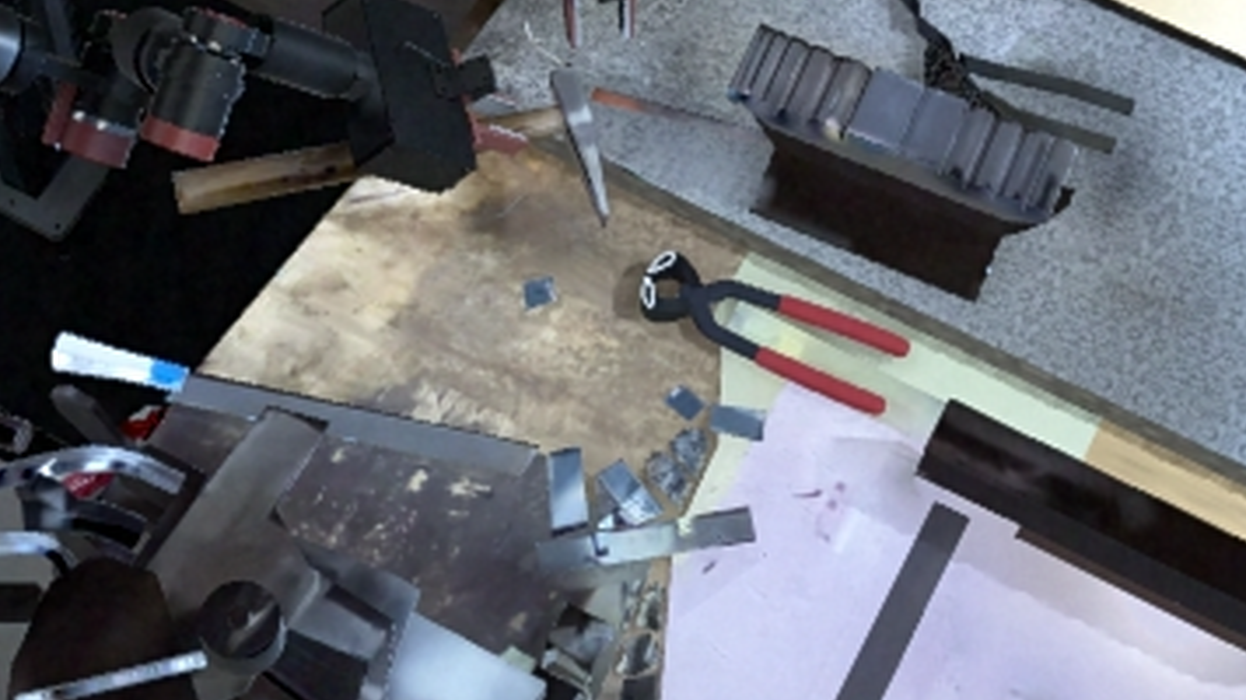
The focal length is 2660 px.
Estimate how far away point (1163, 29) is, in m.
2.157
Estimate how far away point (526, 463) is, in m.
1.993
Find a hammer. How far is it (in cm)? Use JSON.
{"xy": [341, 166], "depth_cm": 203.3}
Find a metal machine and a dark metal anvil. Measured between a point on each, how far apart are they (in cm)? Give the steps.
Metal machine: pixel (148, 617), depth ≈ 179.1 cm
Dark metal anvil: pixel (852, 155), depth ≈ 199.2 cm
Offset in the image plane ≈ 59.0 cm
Depth offset = 199.2 - 179.1 = 20.1 cm
Total distance = √(offset in the image plane² + depth offset²) = √(59.0² + 20.1²) = 62.3 cm
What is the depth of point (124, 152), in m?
2.111
